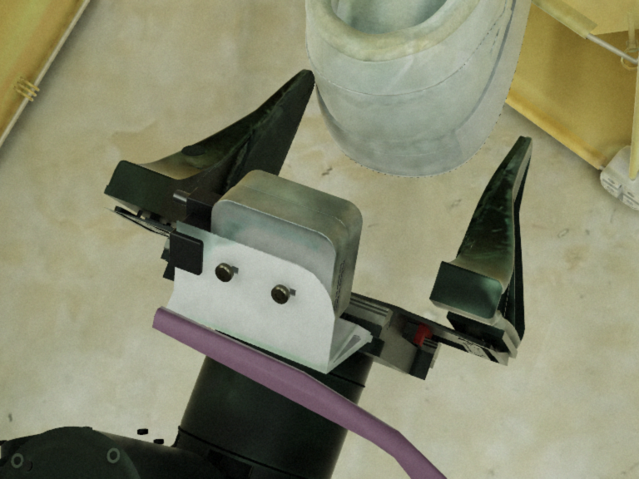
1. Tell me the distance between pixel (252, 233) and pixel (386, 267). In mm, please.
Roughly 353 millimeters.
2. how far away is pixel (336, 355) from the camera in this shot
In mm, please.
Roughly 393 millimeters.
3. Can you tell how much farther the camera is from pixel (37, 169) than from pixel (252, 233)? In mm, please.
Roughly 407 millimeters.
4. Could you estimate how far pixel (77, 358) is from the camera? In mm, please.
Roughly 746 millimeters.
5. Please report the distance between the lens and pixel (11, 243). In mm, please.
Roughly 775 millimeters.
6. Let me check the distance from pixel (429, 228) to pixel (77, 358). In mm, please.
Roughly 210 millimeters.
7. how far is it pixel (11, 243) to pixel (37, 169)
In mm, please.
Roughly 47 millimeters.
